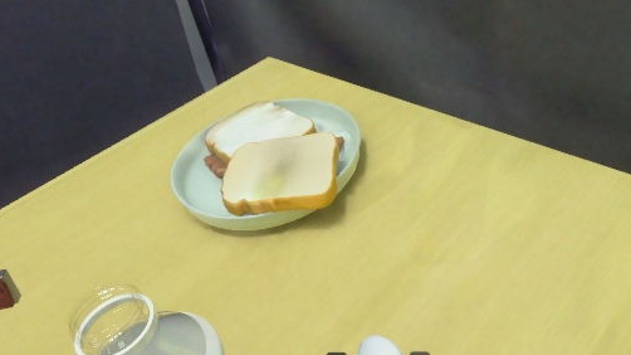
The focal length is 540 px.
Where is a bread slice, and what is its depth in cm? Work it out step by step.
Pixel: (254, 178)
Opposite edges: (222, 179), (336, 169)
Apparent size = sqrt((336 - 222)^2 + (179 - 169)^2) = 114 px
Physical size: about 11.2 cm
Distance from the camera = focal length * physical size / apparent size = 540 * 11.2 / 114 = 53.1 cm
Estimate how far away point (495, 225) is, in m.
0.487
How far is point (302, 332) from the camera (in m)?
0.428
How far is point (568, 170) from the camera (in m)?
0.530
